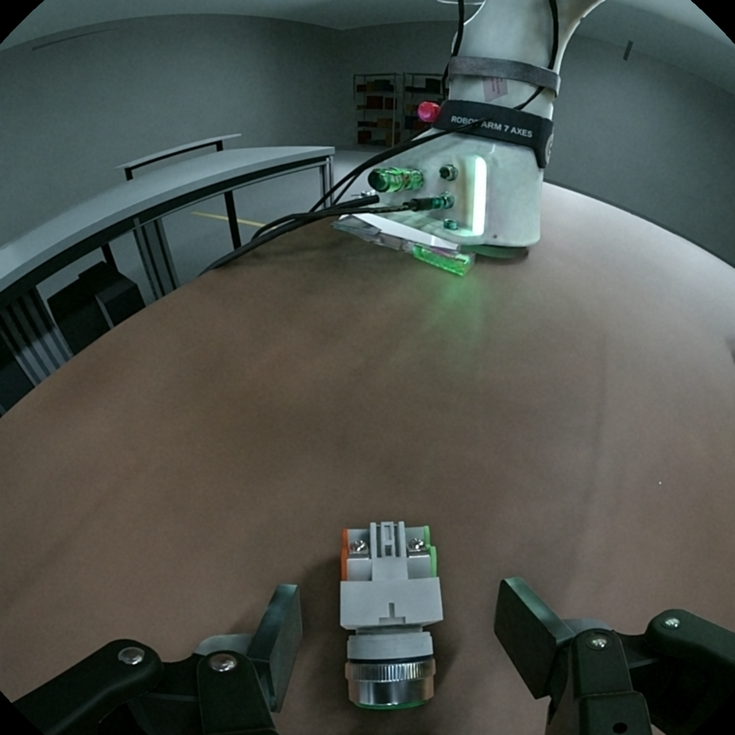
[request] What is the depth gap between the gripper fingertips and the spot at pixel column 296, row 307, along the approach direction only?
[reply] approx. 14.8 cm
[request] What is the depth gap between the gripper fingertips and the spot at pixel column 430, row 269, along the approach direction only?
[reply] approx. 19.0 cm
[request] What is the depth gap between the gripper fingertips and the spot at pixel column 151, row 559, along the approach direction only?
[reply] approx. 2.5 cm
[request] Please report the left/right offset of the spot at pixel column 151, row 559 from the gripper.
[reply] 10.8 cm to the left
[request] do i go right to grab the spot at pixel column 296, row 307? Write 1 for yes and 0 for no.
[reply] 0
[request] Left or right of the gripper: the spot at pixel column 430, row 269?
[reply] right
